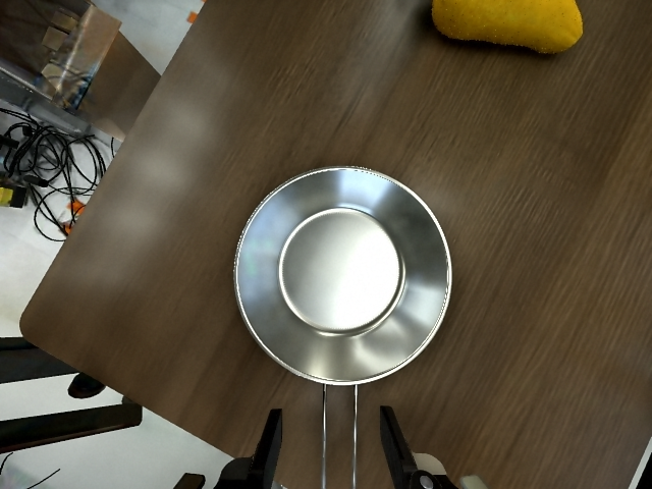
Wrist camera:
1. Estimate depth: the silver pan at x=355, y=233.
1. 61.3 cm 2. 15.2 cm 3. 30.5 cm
2
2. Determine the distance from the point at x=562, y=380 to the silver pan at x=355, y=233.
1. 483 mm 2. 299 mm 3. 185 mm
3
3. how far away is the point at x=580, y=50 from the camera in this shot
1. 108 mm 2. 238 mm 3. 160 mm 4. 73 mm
3
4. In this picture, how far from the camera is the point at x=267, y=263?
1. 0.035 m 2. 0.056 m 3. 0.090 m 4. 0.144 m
4
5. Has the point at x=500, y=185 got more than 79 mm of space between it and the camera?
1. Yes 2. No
1
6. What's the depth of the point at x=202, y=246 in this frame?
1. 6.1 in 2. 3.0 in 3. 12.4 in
1
